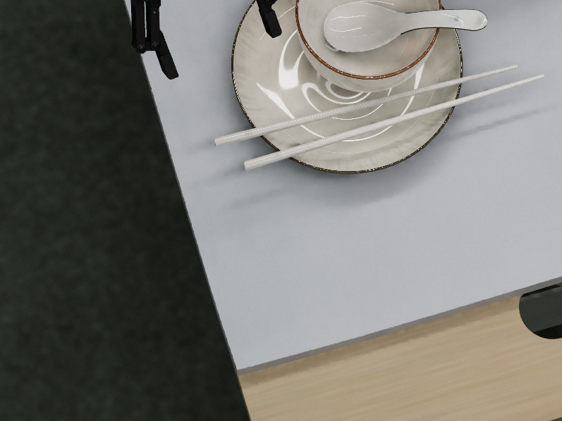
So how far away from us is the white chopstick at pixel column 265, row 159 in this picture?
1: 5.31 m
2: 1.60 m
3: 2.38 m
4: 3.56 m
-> 2
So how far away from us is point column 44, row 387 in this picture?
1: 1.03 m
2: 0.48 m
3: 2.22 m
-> 3
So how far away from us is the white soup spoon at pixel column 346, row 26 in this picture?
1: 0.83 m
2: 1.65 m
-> 2
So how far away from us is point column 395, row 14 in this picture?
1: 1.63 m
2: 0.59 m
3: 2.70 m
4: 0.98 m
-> 1
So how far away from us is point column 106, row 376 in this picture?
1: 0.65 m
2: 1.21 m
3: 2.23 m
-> 3
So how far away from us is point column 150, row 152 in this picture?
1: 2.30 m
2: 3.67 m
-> 1
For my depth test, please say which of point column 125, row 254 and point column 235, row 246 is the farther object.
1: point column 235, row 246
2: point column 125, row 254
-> 2
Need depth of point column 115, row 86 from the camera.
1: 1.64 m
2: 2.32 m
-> 2
